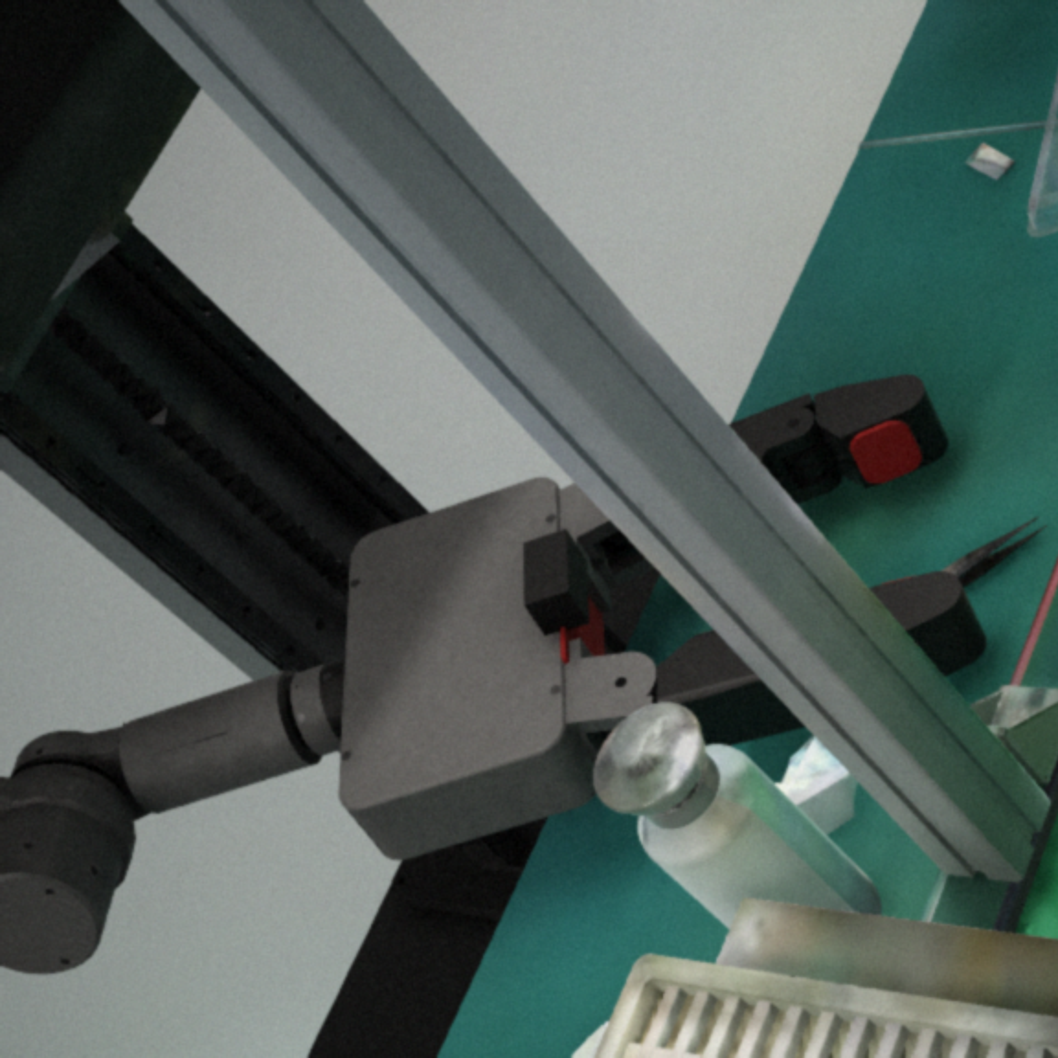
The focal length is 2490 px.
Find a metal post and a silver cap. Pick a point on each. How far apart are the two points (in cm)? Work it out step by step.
Metal post: pixel (337, 149), depth ≈ 73.6 cm
Silver cap: pixel (662, 776), depth ≈ 96.5 cm
Gap in the image plane ≈ 22.7 cm
Depth gap = 96.5 − 73.6 = 22.9 cm
Straight-line distance = √(gap in the image plane² + depth gap²) = √(22.7² + 22.9²) = 32.2 cm
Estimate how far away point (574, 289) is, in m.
0.806
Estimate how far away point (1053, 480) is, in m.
1.157
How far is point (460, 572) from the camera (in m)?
1.202
